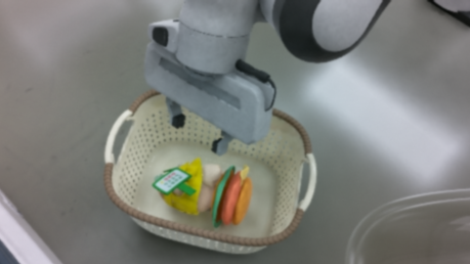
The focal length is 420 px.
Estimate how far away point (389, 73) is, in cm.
90.9
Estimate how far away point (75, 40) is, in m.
0.90
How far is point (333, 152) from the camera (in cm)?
80.7
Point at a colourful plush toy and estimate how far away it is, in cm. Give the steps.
Location: (196, 180)
Opposite edges: (151, 184), (250, 199)
Size in the image = sqrt((250 - 151)^2 + (199 - 184)^2) = 100 px
True size: about 15.0 cm
Distance = focal length * true size / size in the image = 420 * 15.0 / 100 = 63.0 cm
